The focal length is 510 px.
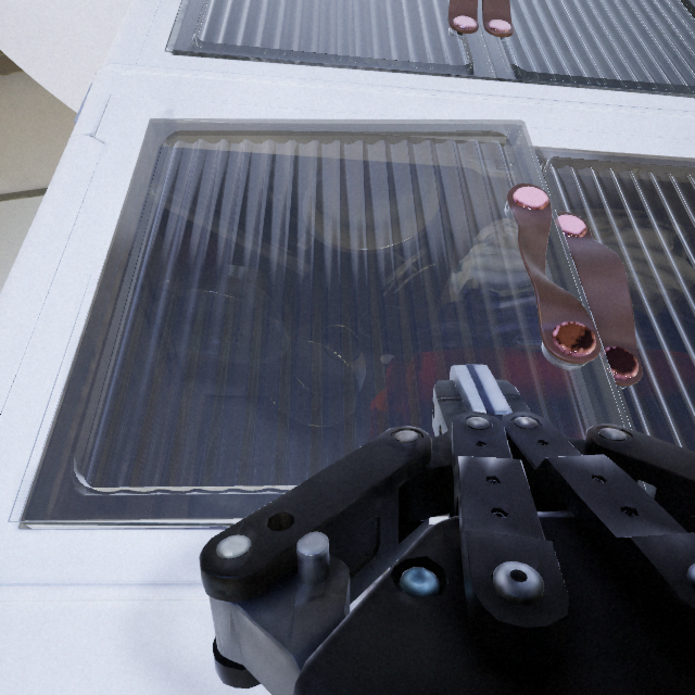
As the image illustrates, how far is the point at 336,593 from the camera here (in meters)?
0.083

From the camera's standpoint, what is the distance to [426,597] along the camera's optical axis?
7.5 centimetres

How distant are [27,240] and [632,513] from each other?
23.4 cm

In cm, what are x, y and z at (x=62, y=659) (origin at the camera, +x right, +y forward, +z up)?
(-7.5, 13.4, -8.3)

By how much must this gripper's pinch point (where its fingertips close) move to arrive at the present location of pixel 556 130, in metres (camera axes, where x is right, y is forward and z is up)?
(0.080, 0.120, 0.139)

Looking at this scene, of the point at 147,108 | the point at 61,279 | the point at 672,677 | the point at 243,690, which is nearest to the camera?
the point at 672,677

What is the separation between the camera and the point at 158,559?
14.9 cm

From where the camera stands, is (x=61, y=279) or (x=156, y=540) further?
(x=61, y=279)

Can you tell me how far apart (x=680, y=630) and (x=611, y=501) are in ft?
0.078

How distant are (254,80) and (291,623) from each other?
286 mm

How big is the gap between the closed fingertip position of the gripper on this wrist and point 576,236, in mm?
119

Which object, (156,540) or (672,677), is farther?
(156,540)

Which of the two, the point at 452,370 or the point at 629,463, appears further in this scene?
the point at 452,370

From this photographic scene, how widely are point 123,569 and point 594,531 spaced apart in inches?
5.01

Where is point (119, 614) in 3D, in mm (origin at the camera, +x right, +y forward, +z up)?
(-63, 141, -74)

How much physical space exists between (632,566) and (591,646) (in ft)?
0.046

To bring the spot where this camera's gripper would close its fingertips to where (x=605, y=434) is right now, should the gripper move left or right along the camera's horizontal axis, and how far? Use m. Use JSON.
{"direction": "right", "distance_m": 0.019}

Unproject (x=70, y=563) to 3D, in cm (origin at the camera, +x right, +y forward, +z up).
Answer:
(-8.0, 14.6, -6.2)

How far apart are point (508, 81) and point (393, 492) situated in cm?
29.7

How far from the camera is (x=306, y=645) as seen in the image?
74 millimetres

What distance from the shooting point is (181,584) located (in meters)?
0.146

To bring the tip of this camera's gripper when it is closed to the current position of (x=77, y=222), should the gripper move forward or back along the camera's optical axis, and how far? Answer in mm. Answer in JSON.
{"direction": "forward", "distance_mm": 49}

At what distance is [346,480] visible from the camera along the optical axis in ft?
0.334

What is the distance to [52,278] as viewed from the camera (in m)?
0.200

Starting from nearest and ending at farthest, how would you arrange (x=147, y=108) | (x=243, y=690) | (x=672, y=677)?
(x=672, y=677) → (x=243, y=690) → (x=147, y=108)

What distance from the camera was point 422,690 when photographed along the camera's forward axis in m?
0.062

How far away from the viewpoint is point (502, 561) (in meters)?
0.070
